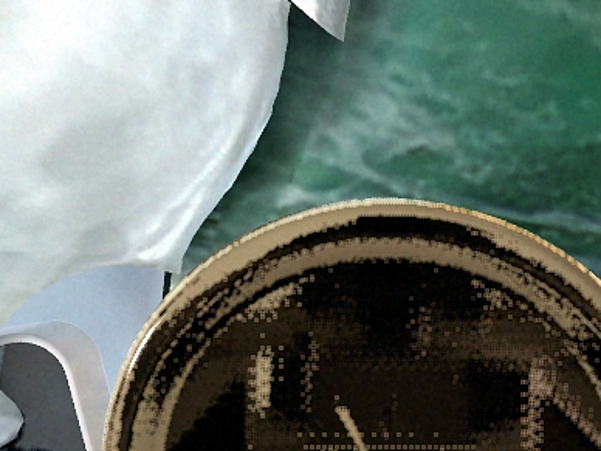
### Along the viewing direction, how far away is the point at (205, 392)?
It's roughly 0.056 m from the lens.

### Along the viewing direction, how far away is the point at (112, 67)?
It's roughly 0.068 m from the lens.

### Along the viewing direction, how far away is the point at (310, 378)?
It's roughly 0.054 m from the lens.

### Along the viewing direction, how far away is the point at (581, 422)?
It's roughly 0.050 m from the lens.

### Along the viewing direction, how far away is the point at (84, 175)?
It's roughly 0.078 m from the lens.

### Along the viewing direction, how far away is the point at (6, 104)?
It's roughly 0.065 m from the lens.

